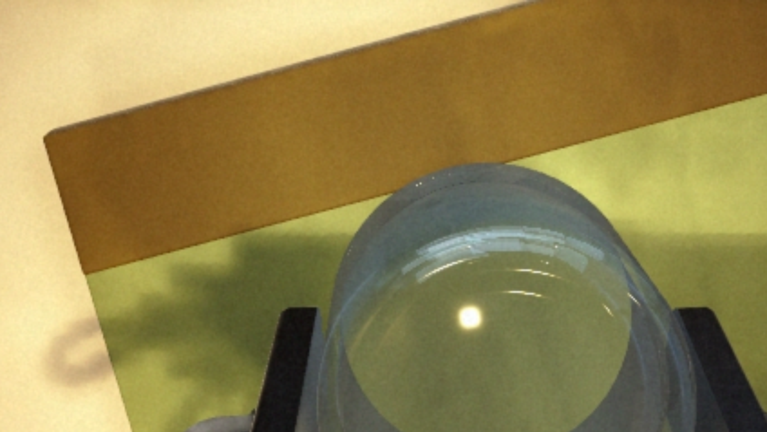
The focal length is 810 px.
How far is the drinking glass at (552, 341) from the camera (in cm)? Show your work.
True span ≈ 5.6 cm
Opposite edges: (324, 341), (685, 341)
Apparent span = 685 − 324 = 361 px
Depth = focal length × true span ÷ apparent span = 810 × 5.6 ÷ 361 = 12.6 cm
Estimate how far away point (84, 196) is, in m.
0.205
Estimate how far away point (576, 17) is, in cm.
20.0
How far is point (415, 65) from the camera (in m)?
0.201
